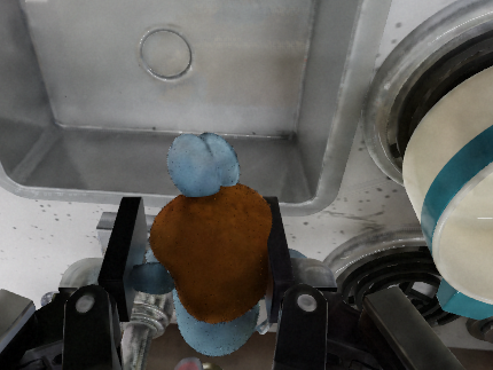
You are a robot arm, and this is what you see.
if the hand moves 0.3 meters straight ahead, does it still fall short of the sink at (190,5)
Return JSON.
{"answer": false}

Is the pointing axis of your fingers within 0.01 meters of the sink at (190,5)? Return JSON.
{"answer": false}

